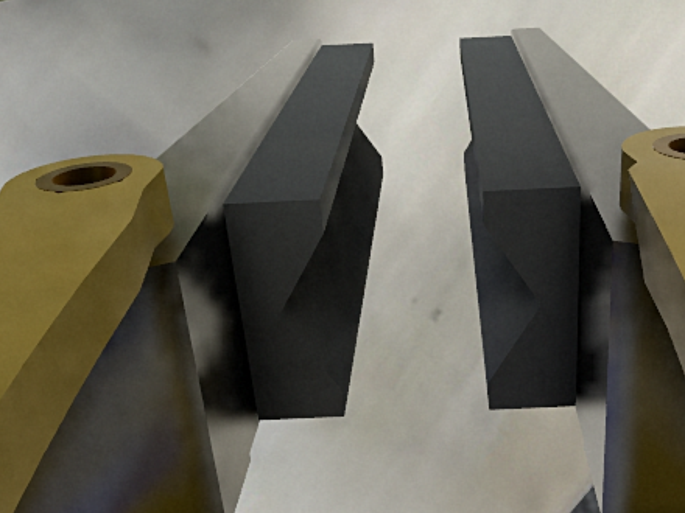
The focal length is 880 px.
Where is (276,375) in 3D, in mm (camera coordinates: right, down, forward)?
(-6, 10, 76)

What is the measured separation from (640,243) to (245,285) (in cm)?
3.5

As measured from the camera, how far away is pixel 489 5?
0.619 ft

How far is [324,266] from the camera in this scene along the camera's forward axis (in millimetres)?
89

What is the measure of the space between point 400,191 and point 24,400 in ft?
0.536

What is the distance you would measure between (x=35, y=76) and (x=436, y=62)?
8.8 centimetres

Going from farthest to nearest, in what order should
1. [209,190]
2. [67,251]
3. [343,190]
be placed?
[343,190]
[209,190]
[67,251]

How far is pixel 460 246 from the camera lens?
0.197 meters

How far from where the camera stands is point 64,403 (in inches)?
1.59

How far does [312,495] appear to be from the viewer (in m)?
0.209

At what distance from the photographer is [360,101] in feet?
0.347

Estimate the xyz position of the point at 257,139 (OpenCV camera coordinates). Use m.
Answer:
(-0.008, -0.011, 0.084)

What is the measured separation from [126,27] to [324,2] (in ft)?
0.141

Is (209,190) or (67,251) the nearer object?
(67,251)

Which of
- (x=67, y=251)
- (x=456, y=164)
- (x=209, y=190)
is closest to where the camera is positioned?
(x=67, y=251)

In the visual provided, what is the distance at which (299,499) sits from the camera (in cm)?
20.9

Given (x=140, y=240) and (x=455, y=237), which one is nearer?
(x=140, y=240)

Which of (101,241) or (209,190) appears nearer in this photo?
(101,241)

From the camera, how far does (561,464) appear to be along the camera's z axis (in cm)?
20.1

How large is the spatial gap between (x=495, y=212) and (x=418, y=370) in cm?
13.7

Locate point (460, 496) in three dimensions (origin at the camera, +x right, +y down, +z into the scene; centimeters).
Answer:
(2.8, 5.7, 20.5)

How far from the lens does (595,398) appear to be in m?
0.063
